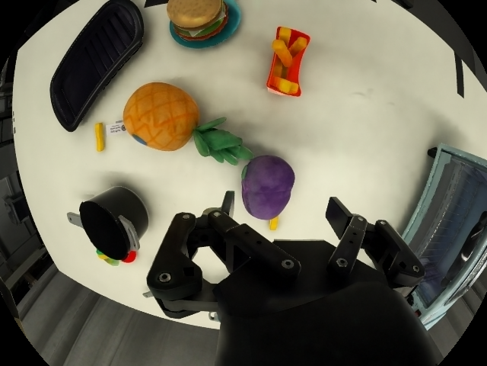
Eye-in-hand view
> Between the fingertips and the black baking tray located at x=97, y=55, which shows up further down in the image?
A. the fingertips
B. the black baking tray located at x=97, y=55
A
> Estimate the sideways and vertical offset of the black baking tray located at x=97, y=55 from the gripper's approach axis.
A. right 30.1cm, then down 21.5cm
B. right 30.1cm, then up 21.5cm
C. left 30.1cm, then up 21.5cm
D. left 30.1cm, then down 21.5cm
C
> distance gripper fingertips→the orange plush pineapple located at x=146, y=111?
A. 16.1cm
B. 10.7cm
A
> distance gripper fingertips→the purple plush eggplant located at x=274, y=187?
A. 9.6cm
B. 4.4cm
B
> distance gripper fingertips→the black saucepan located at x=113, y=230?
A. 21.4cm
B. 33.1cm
B
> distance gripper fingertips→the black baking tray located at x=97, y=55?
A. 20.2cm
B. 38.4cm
B
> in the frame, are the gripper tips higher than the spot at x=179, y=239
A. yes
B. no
A
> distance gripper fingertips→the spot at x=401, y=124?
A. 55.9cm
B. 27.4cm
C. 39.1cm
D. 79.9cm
B
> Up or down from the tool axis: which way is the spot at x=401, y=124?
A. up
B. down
A
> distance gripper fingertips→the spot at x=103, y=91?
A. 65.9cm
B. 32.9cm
B
